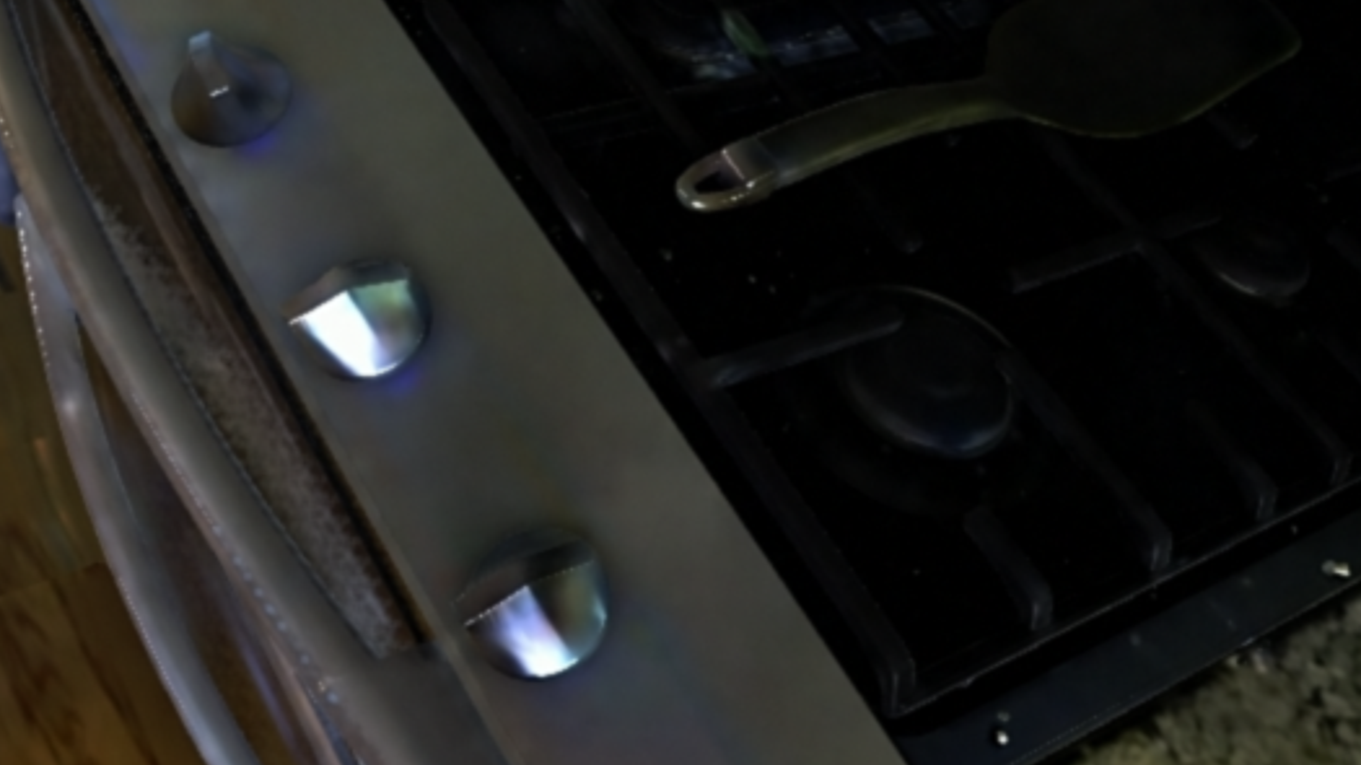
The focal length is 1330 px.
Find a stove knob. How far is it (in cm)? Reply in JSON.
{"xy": [369, 315], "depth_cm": 44.7}
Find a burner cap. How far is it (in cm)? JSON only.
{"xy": [937, 385], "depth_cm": 52.1}
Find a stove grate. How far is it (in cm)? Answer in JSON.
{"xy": [1256, 488], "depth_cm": 48.9}
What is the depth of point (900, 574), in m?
0.488
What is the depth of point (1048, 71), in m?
0.600
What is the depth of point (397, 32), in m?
0.524
